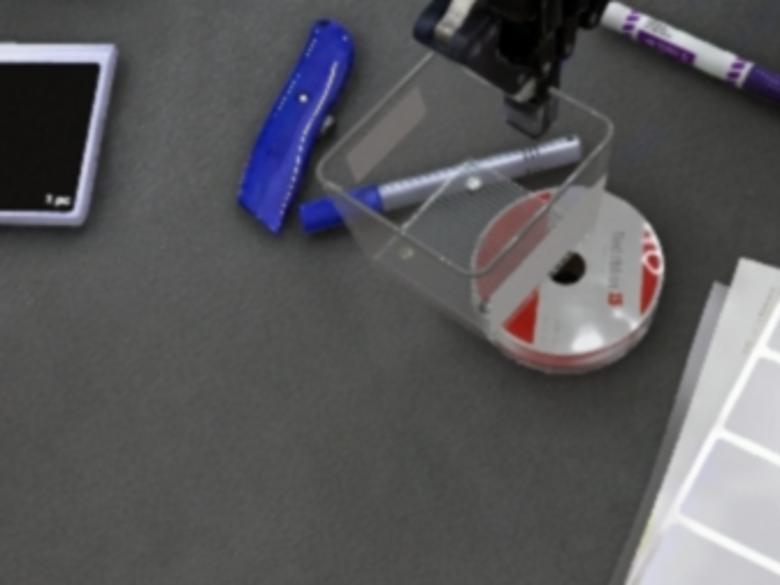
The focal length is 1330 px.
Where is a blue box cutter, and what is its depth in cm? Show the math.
Location: (261, 189)
Edges: (271, 110), (322, 136)
Apparent span = √((322 - 271)² + (136 - 110)²) = 57 px
True span ≈ 3.3 cm
Depth = focal length × true span / apparent span = 1330 × 3.3 / 57 = 77.0 cm
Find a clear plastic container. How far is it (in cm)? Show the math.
Location: (495, 249)
Edges: (385, 95), (566, 260)
Apparent span = √((566 - 385)² + (260 - 95)²) = 245 px
True span ≈ 11.4 cm
Depth = focal length × true span / apparent span = 1330 × 11.4 / 245 = 61.9 cm
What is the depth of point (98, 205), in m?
0.761
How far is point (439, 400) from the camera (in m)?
0.692
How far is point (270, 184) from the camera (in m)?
0.741
